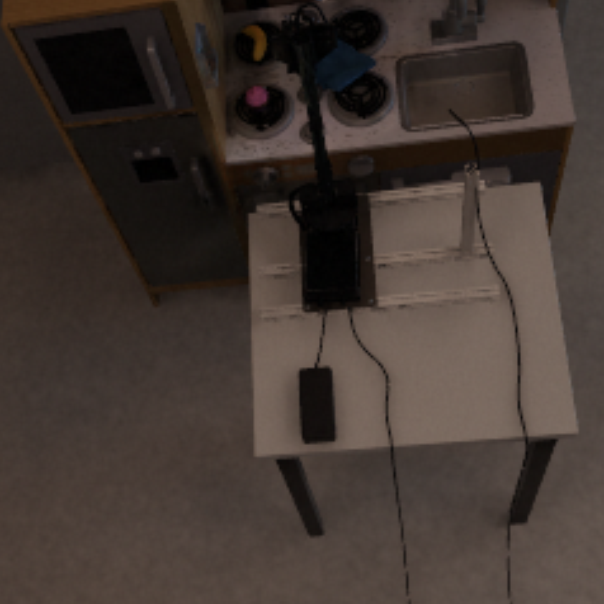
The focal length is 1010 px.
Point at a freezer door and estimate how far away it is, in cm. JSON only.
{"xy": [128, 49], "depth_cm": 174.8}
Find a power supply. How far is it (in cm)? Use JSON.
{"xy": [318, 407], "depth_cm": 172.2}
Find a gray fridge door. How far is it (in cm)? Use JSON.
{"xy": [166, 161], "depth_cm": 213.2}
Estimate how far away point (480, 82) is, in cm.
210.5
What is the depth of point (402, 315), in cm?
179.5
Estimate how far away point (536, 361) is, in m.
1.723
